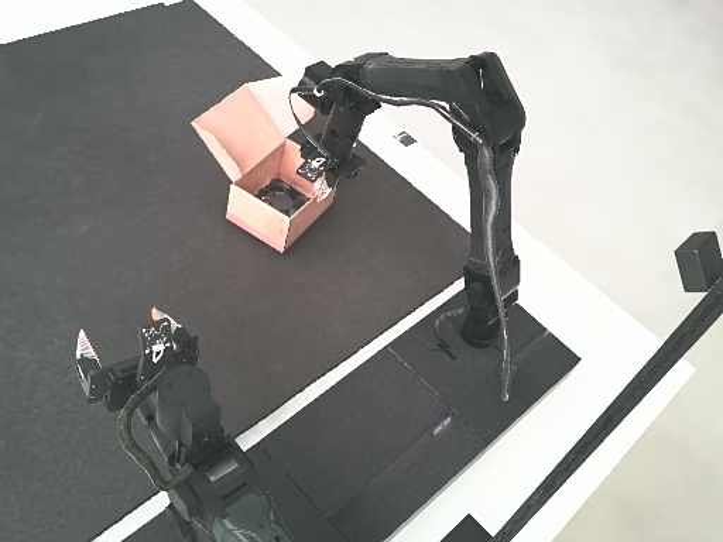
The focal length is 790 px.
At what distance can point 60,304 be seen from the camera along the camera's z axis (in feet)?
4.037

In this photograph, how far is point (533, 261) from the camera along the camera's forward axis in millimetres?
1553

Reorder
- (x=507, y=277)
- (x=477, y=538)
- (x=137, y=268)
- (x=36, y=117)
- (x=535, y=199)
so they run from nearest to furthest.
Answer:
(x=477, y=538) → (x=507, y=277) → (x=137, y=268) → (x=36, y=117) → (x=535, y=199)

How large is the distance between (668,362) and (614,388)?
706 millimetres

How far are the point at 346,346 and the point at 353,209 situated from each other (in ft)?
1.068

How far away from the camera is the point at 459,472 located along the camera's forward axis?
3.798 ft

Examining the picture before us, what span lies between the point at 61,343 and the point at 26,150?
0.436 m

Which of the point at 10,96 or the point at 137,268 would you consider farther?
the point at 10,96

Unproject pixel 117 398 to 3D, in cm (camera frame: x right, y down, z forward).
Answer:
(-28.3, 14.9, 91.4)

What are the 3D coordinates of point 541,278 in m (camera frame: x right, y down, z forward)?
(0.350, 0.015, 1.527)

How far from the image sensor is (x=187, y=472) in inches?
33.02

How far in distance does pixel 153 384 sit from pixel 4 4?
125.4 centimetres

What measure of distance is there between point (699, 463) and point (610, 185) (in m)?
1.159

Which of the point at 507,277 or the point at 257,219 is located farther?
the point at 257,219

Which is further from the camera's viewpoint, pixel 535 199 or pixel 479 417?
pixel 535 199

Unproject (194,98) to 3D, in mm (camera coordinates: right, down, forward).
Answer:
(-346, -358, 1626)

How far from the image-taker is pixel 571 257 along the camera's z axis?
8.805 ft

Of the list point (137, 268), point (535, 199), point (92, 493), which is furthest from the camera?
point (535, 199)

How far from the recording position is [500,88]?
109.1cm

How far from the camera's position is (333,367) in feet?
4.194

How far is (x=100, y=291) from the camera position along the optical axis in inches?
49.73

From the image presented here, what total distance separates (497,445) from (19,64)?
3.876 ft

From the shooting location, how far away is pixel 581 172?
9.874 feet
